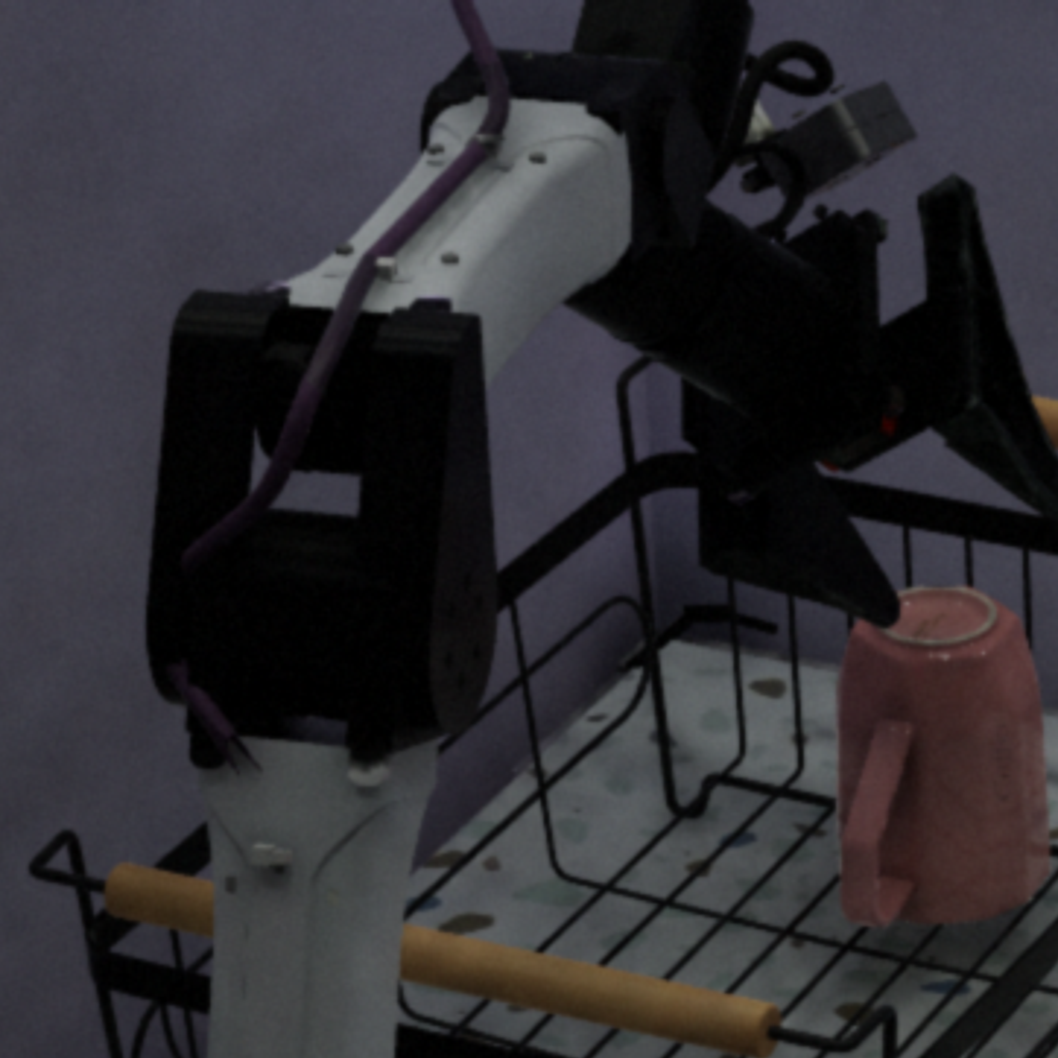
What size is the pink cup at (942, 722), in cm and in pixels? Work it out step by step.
Actual size ≈ 12.9 cm
Edges: (942, 584), (942, 922)
Size in pixels = 922 − 584 = 338 px
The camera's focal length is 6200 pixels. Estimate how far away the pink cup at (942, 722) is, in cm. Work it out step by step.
Depth = focal length × actual size ÷ size in pixels = 6200 × 12.9 ÷ 338 = 236.6 cm
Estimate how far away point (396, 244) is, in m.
1.896
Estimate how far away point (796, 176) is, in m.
2.191
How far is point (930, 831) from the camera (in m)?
2.348
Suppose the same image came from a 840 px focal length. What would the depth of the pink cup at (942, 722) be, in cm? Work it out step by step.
Depth = focal length × actual size ÷ size in pixels = 840 × 12.9 ÷ 338 = 32.1 cm
